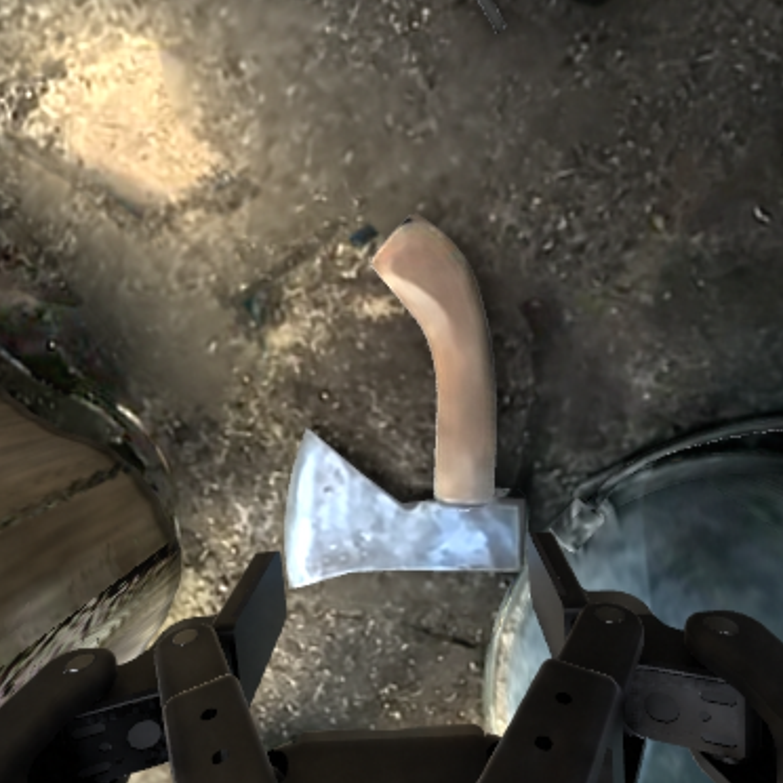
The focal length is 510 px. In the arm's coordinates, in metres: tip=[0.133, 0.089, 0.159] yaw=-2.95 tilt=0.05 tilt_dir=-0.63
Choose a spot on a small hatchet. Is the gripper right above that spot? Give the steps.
Small hatchet: pixel (367, 533)
Where the gripper would land: (420, 446)
Gap right in the picture ≈ -0.034 m
Gap up in the picture ≈ -0.045 m
Picture right, in the arm's axes = (cos(yaw), sin(yaw)) = (cos(-2.95), sin(-2.95)) = (-0.982, -0.190)
Picture up, in the arm's axes = (-sin(yaw), cos(yaw)) = (0.190, -0.982)
Move = gap right × picture right + gap up × picture up = -0.034 × (-0.982, -0.190) + (-0.045) × (0.190, -0.982) = (0.025, 0.051) m
Goal = tip + move = (0.133, 0.089) + (0.025, 0.051) = (0.158, 0.140) m
Distance to move = √(0.025² + 0.051²) = 0.057 m
Lined up (within 0.02 m)? 0.057 ≥ 0.02, so no
